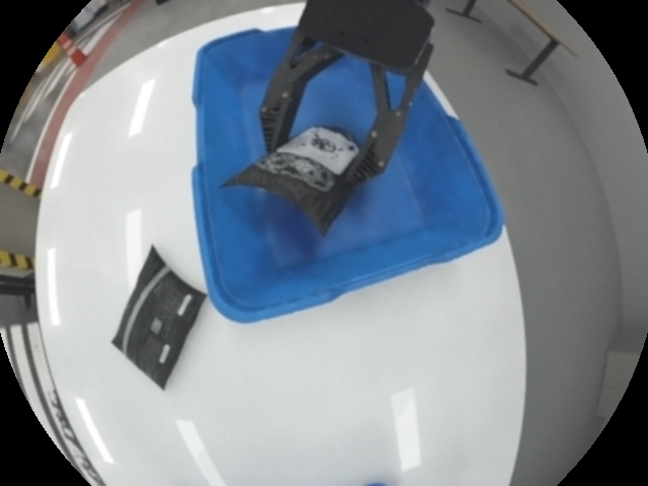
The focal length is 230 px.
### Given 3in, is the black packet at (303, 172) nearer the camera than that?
No

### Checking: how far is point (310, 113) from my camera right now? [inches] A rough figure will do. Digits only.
10

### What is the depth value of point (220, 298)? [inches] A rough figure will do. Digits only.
5

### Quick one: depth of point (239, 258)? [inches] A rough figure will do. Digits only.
7

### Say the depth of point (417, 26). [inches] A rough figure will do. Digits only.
3

